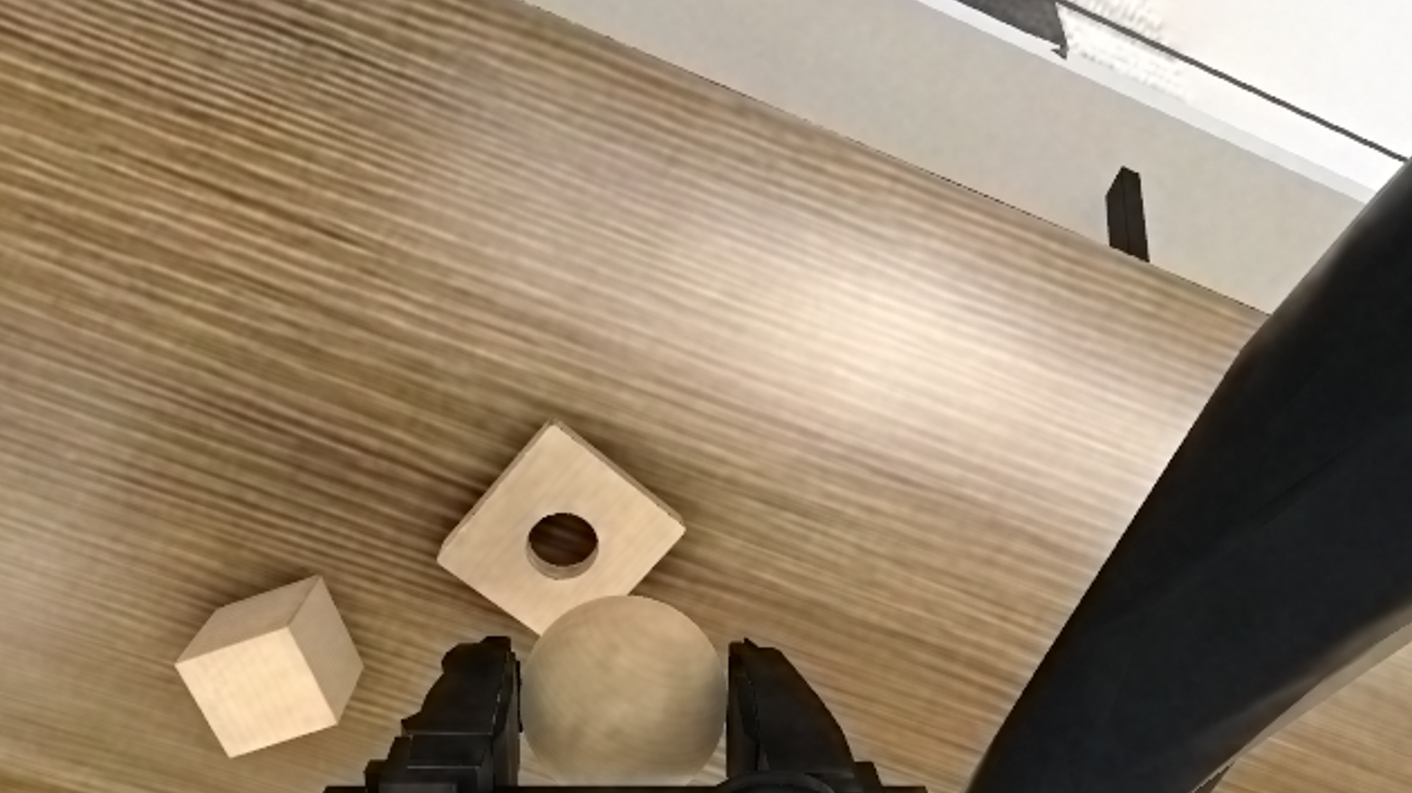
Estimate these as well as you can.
Q: What gripper opening do I need for the wooden cube at pixel column 258, row 646? Roughly is fine.
A: Roughly 4 cm.
Q: If I'm looking through this camera, how far away is the square wooden plate at pixel column 630, row 525? Roughly is fine.
A: About 26 cm from the camera.
Q: What's the camera depth reading for the wooden ball at pixel column 626, row 659? Roughly is fine.
A: It's about 20 cm away.
Q: Kindly provide the distance between the square wooden plate at pixel column 630, row 525 and the wooden ball at pixel column 626, row 659. Roughly is fine.
A: Best guess: 7 cm.
